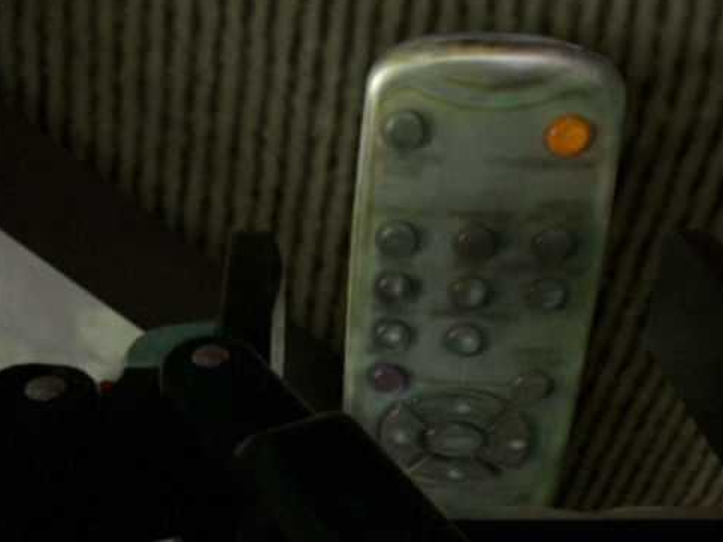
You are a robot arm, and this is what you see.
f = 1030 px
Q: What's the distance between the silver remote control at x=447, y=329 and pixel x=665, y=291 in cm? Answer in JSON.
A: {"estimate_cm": 4.4}
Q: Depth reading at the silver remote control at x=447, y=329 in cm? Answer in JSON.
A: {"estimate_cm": 19.6}
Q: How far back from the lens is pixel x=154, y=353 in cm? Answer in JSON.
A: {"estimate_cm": 13.1}
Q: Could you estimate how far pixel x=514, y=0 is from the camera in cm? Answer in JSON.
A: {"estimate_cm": 19.2}
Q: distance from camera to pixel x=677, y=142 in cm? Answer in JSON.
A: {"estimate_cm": 19.8}
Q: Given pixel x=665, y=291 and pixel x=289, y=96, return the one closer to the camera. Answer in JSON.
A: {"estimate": "pixel x=665, y=291"}
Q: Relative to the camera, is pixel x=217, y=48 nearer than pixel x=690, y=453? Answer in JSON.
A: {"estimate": true}
